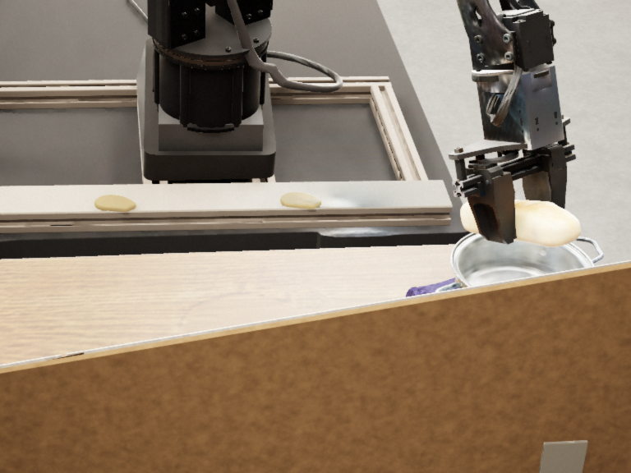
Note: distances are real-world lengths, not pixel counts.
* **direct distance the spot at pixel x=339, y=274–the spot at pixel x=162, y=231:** 0.18 metres
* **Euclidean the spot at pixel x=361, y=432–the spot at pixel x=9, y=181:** 0.59 metres
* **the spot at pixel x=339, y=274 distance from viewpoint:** 1.09 metres
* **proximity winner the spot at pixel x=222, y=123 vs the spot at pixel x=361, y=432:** the spot at pixel x=361, y=432
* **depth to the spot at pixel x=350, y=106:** 1.40 metres
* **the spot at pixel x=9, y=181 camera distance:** 1.25 metres
